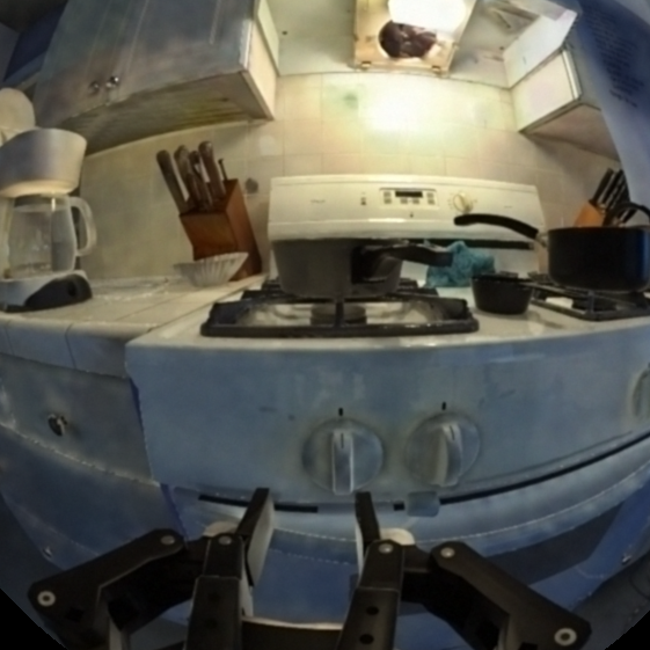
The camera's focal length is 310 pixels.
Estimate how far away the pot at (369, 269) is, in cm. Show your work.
Actual size ~ 5.8 cm
Opposite edges: (360, 237), (360, 296)
Size in pixels = 296 - 237 = 59 px
Distance = focal length * actual size / size in pixels = 310 * 5.8 / 59 = 30.5 cm
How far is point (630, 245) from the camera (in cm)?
26.7
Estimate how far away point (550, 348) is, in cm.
20.5
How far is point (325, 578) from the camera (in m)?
0.227
